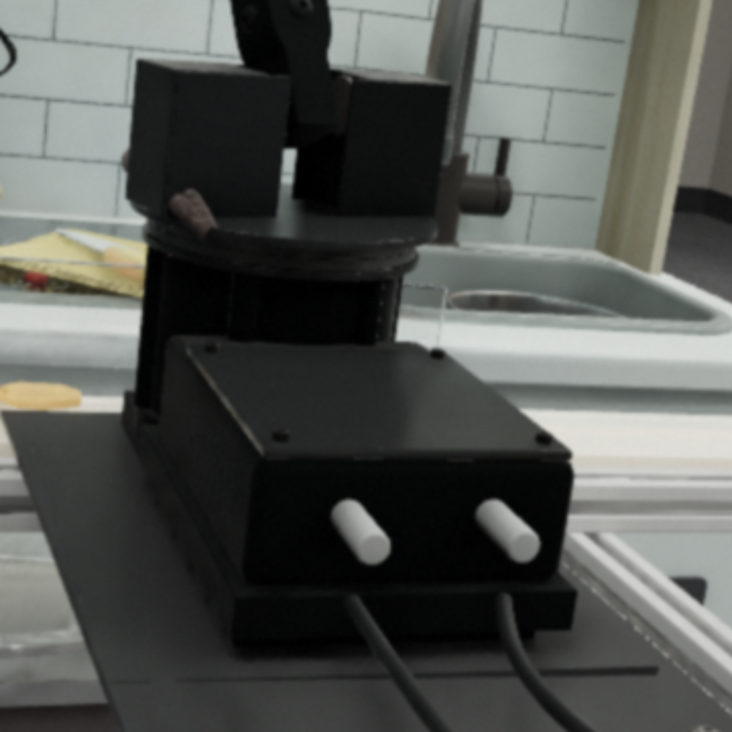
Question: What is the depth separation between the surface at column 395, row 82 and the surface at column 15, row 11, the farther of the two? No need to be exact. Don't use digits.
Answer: Forty centimetres

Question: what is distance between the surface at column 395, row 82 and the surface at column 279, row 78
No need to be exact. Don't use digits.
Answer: Five centimetres

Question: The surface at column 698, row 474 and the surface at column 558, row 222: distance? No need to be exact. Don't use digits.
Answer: Forty-nine centimetres

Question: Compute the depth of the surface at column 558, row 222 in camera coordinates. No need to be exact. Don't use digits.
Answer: One hundred nine centimetres

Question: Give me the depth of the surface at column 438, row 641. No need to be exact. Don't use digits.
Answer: Forty-two centimetres

